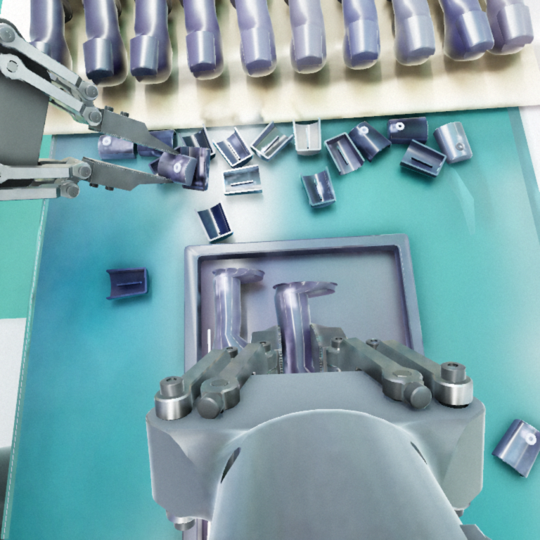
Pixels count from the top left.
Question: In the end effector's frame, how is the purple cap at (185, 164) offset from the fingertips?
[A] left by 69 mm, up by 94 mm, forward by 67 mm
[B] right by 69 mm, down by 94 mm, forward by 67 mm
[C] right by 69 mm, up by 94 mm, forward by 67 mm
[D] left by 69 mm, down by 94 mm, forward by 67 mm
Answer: [A] left by 69 mm, up by 94 mm, forward by 67 mm

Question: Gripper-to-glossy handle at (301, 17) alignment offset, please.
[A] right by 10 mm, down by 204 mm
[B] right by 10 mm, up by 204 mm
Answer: [B] right by 10 mm, up by 204 mm

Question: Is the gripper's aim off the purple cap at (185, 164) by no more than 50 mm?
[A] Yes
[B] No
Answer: [B] No

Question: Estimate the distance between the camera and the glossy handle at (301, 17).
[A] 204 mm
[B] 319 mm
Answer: [B] 319 mm

